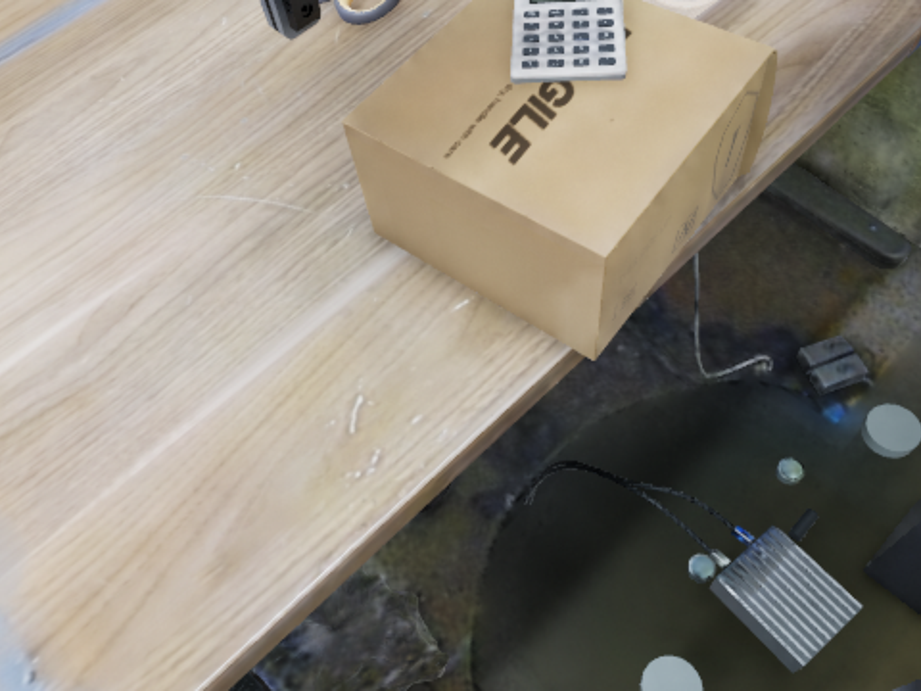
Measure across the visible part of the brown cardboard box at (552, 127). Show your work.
True span ≈ 17.2 cm
Endpoints: (419, 49), (705, 217)
Span in the image = √((705 − 419)² + (217 − 49)²) = 332 px
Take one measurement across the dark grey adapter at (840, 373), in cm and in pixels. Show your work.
True span ≈ 8.5 cm
Endpoints: (813, 383), (865, 364)
Span in the image = √((865 − 813)² + (383 − 364)²) = 55 px
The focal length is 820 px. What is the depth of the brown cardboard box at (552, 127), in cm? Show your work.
Distance from the camera = focal length × true span / span in the image = 820 × 17.2 / 332 = 42.5 cm
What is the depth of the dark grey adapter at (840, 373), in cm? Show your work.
Distance from the camera = focal length × true span / span in the image = 820 × 8.5 / 55 = 126.7 cm
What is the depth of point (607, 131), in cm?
37.3
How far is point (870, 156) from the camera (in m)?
1.402
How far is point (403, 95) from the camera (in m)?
0.404
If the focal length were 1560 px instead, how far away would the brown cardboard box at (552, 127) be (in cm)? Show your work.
Distance from the camera = focal length × true span / span in the image = 1560 × 17.2 / 332 = 80.8 cm
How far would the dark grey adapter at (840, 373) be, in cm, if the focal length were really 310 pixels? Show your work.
Distance from the camera = focal length × true span / span in the image = 310 × 8.5 / 55 = 47.9 cm
